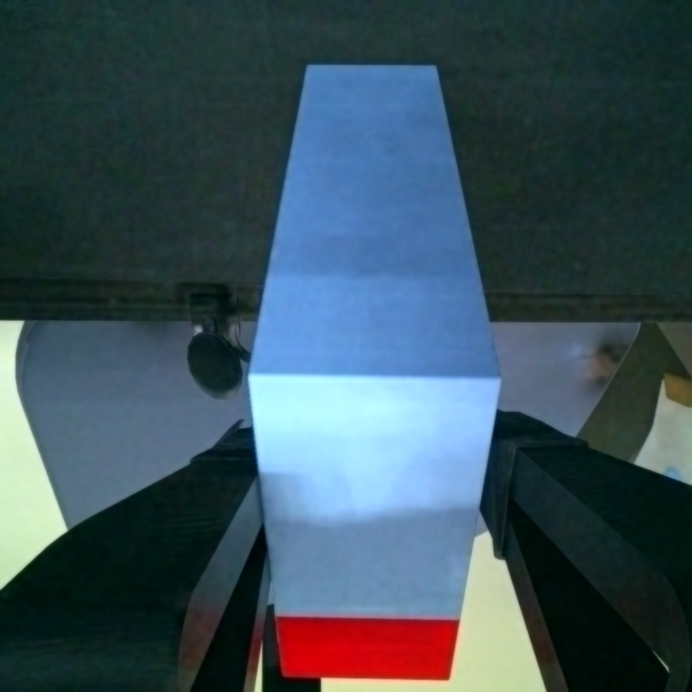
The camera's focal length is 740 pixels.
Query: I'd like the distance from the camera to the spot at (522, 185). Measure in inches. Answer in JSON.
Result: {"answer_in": 11.3}
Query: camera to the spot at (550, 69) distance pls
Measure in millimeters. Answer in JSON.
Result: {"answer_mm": 259}
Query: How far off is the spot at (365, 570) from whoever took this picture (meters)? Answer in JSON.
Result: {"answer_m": 0.123}
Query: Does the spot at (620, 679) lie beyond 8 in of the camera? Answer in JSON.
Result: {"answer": false}
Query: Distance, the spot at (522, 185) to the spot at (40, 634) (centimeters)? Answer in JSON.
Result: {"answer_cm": 25.5}
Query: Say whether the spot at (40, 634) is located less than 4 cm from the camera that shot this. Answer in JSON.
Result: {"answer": false}
